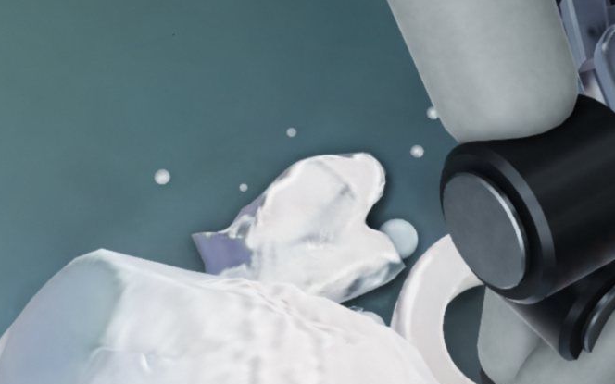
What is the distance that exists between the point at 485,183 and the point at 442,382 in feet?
1.078

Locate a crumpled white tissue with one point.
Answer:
[300, 250]

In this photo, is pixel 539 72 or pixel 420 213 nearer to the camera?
pixel 539 72

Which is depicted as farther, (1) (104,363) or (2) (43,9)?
(2) (43,9)

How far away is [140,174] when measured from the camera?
911 mm

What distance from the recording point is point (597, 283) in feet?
1.804

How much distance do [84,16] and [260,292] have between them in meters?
0.282

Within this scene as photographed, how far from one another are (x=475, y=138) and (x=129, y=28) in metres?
0.458

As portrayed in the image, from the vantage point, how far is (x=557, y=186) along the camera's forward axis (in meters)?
0.503

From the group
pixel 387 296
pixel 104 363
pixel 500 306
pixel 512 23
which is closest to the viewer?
pixel 512 23

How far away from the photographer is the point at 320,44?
931mm

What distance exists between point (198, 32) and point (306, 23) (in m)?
0.069

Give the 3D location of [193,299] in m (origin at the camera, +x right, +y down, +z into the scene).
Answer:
(-0.057, 0.054, 0.728)

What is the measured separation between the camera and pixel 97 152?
91.5 centimetres

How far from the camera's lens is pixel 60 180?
910 millimetres

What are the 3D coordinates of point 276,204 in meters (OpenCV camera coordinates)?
(-0.019, 0.008, 0.883)

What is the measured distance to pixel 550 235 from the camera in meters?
0.499

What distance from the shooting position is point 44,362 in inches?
29.76
